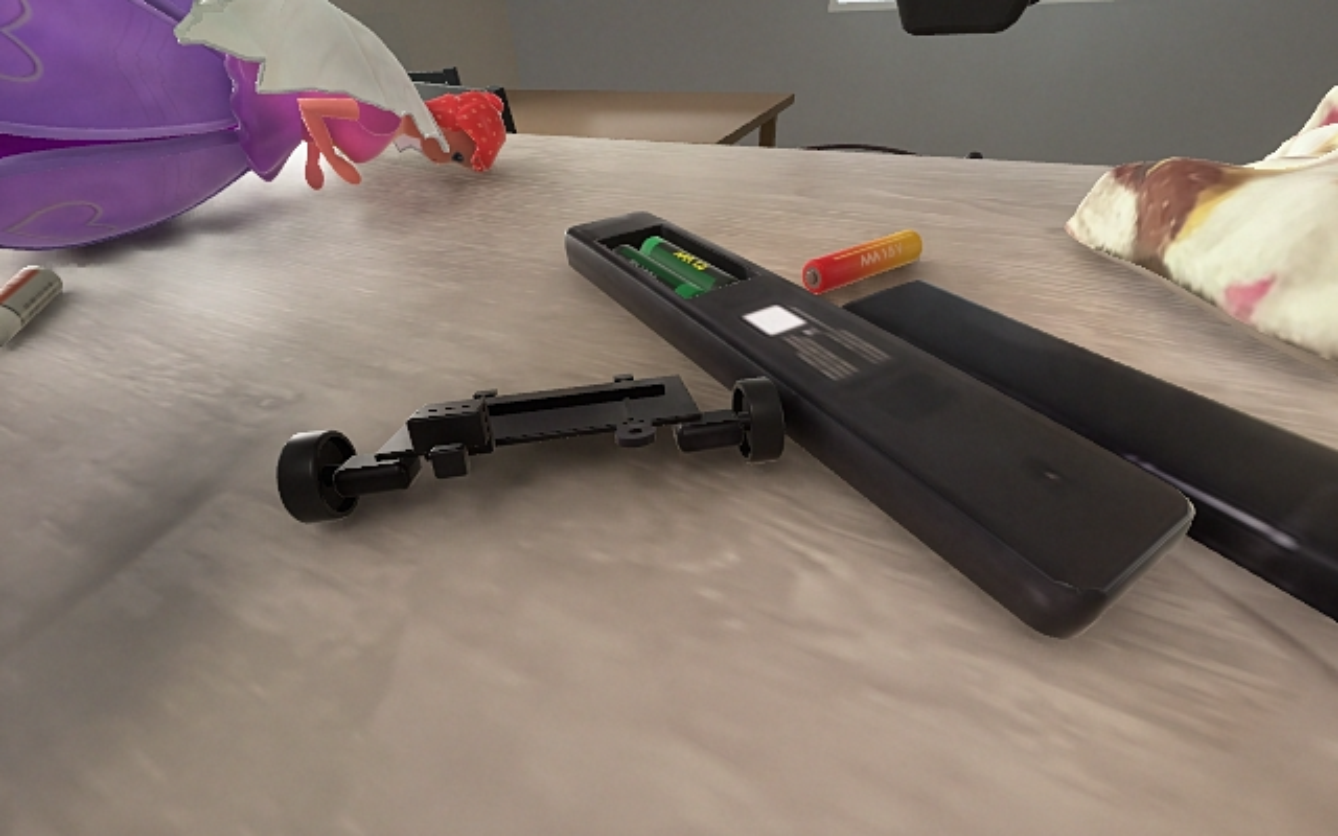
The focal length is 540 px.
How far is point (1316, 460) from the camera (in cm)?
9.0
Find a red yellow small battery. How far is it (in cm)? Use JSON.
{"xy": [874, 260], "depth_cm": 16.4}
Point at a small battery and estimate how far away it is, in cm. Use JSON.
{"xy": [32, 299], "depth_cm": 17.1}
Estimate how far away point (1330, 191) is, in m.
0.118
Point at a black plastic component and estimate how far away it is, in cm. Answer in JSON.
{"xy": [308, 483], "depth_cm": 8.8}
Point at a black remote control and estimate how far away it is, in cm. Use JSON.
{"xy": [987, 502], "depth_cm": 7.9}
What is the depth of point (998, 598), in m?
0.077
